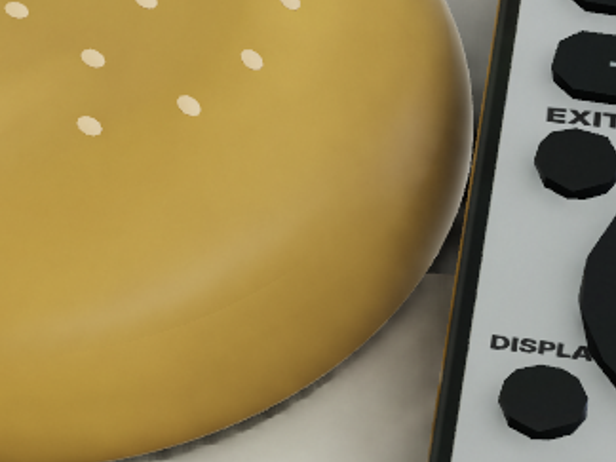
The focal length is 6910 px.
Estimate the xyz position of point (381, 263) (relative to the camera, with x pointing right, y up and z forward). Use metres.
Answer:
(0.006, -0.003, 0.557)

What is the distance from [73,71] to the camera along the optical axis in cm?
56.0

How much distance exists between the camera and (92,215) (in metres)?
0.551

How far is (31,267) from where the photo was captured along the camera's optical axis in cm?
54.9

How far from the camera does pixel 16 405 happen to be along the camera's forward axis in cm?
54.8

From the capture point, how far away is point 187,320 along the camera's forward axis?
54.9 centimetres

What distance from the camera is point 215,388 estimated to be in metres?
0.551

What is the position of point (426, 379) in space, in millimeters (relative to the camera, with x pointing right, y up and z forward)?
(10, -12, 559)

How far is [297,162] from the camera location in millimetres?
555

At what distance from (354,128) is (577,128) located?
2.3cm

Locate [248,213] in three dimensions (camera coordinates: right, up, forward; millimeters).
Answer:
(-5, 1, 552)

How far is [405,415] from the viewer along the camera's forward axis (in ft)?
1.826

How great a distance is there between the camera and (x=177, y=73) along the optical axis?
55.9cm
